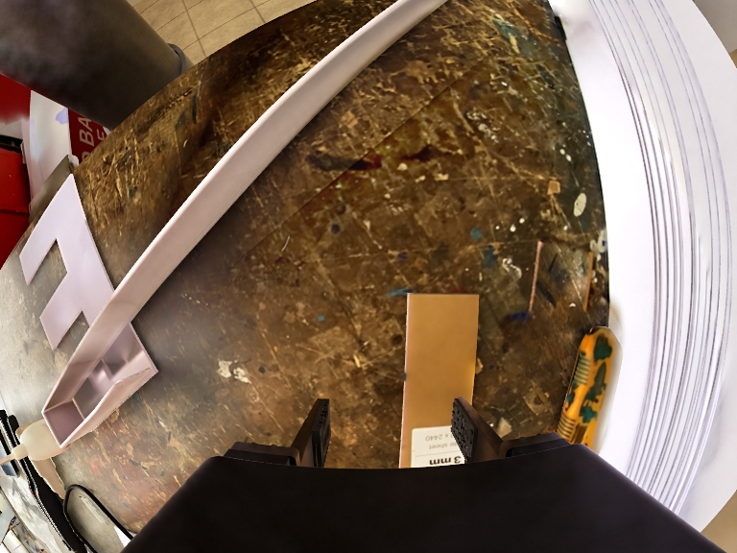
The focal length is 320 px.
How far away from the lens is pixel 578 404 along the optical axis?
7.33 inches

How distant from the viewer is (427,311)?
200 mm

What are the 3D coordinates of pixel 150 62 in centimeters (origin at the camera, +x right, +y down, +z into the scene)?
(-28.2, -27.6, 28.3)

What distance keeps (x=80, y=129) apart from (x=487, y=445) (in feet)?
3.96

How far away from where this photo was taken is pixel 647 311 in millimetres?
195

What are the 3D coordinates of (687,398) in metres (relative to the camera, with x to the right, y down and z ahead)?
(0.302, 0.116, 0.180)

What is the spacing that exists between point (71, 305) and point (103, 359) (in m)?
0.06

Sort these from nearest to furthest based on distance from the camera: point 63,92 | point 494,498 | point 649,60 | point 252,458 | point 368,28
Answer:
1. point 494,498
2. point 252,458
3. point 368,28
4. point 649,60
5. point 63,92

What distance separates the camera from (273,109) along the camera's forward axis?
6.20 inches

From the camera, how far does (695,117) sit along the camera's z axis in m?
0.17

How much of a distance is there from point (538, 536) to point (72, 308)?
13.78 inches

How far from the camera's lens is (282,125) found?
17.8 centimetres

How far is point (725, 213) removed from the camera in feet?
0.56

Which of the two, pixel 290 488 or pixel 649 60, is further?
pixel 649 60

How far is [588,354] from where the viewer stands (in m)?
0.19

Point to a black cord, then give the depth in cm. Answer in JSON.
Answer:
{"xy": [130, 536], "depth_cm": 20.6}

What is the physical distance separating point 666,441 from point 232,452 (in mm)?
358
